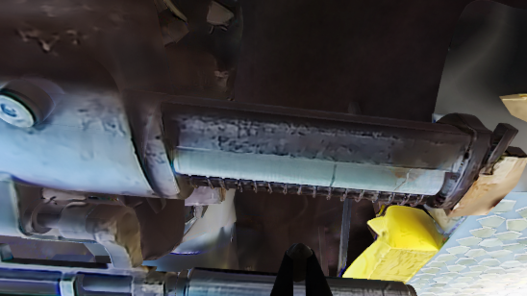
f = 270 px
1. What's the horizontal offset of the long cylinder at (257,294) from the tool tip in this view (cm)?
4.1 centimetres to the left
2. What's the horizontal offset of the tan block at (515,162) from the tool tip in this view (cm)?
18.3 centimetres to the right
3. What's the horizontal offset of the dark brown elongated bar at (235,125) from the tool tip in this view (cm)?
4.8 centimetres to the left
4. how far in front of the tool tip is the dark brown elongated bar at (235,125), along the approach
Use cm.
About 11.4 centimetres
5. From the fingertips, how far forward (along the gripper axis) is the long cylinder at (257,294) (cm)?
About 7.1 centimetres
6. How far forward must the end effector still travel before its fingertips come level with the tan block at (515,162) (cm)?
About 10.7 centimetres
